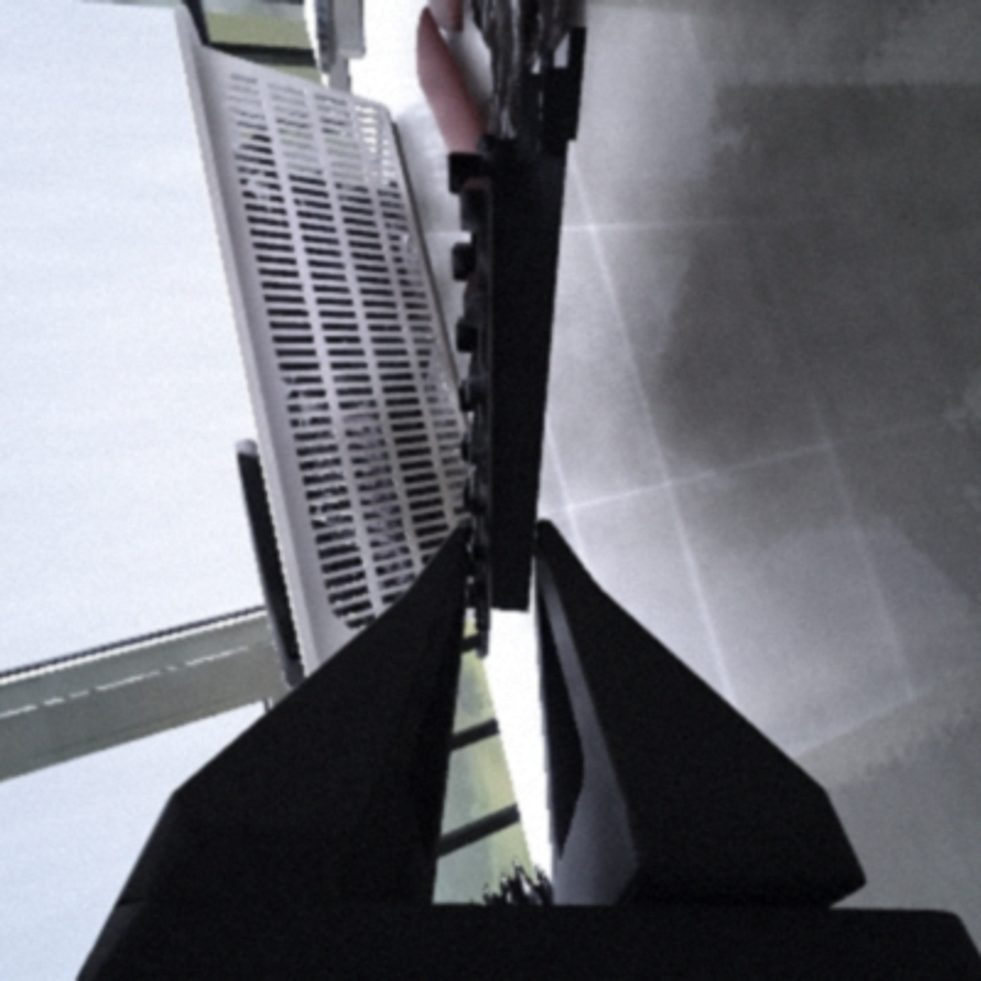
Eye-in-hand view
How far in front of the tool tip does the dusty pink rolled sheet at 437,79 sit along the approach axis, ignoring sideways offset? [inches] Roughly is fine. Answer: 9 in
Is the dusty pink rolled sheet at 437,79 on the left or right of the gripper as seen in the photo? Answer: Left
